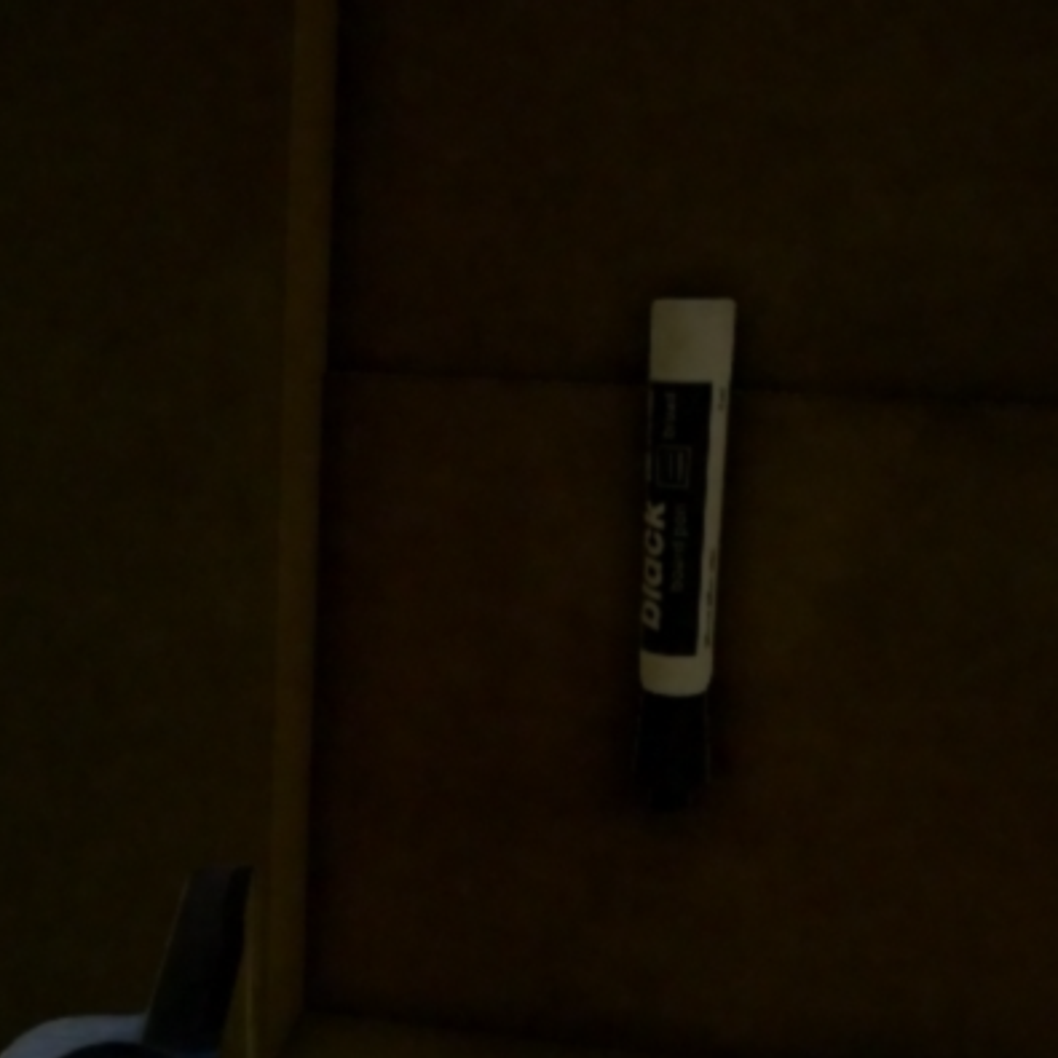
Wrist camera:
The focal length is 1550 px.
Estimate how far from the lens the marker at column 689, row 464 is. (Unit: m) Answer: 0.354 m
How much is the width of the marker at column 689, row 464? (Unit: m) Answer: 0.018 m
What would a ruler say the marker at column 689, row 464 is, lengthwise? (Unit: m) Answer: 0.091 m
